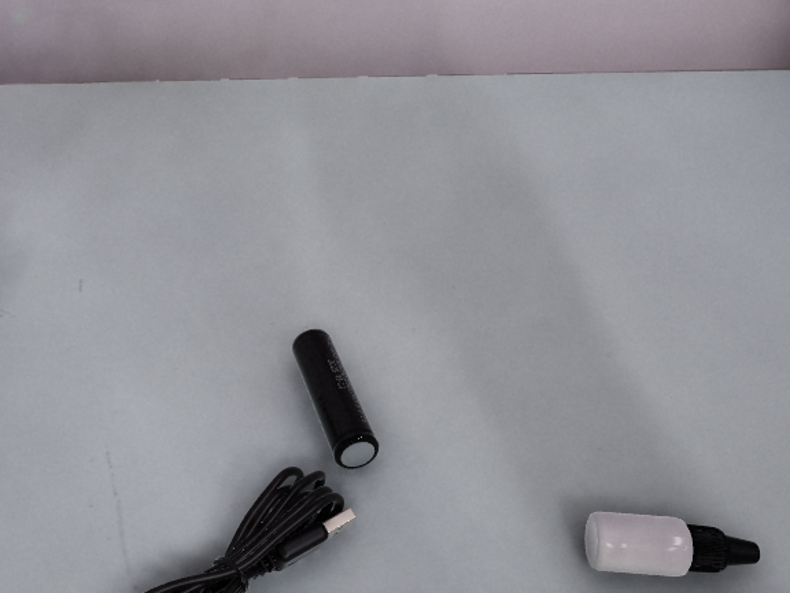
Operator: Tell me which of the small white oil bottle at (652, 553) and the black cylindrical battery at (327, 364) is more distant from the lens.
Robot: the black cylindrical battery
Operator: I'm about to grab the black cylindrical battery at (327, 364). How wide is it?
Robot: roughly 0.7 inches
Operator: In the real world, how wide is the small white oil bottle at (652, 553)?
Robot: roughly 0.8 inches
